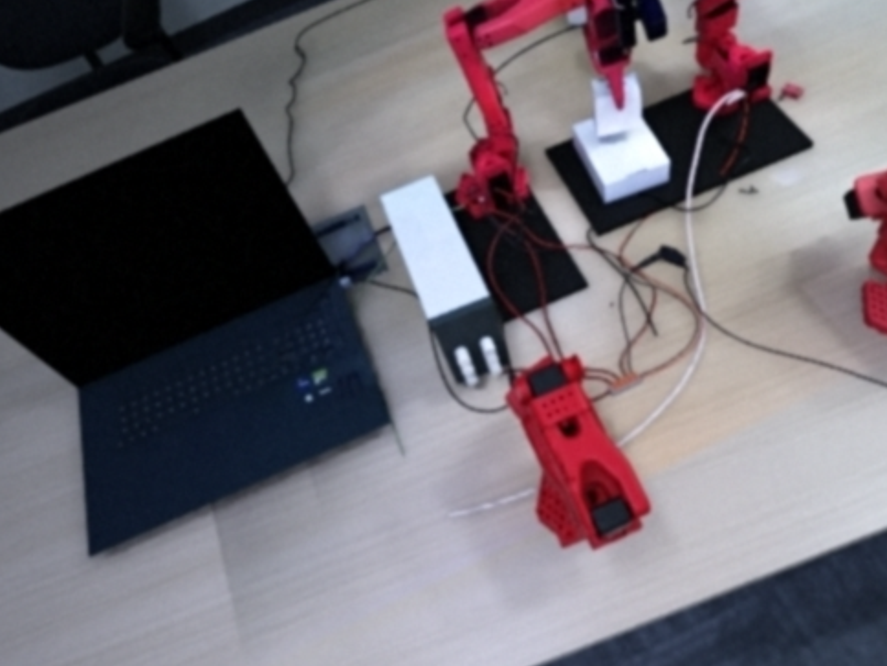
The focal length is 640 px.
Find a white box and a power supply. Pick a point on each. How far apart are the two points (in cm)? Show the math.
White box: at (635, 156), depth ~ 86.9 cm
Power supply: at (442, 261), depth ~ 72.3 cm
Difference in the image plane ~ 30.7 cm
Depth difference = 86.9 - 72.3 = 14.6 cm
Total distance = sqrt(difference in the image plane**2 + depth difference**2) = sqrt(30.7**2 + 14.6**2) = 34.0 cm
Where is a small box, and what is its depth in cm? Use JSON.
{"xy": [602, 111], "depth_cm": 83.5}
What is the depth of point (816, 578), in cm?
131.0
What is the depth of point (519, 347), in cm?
81.2
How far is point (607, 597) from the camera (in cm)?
65.2
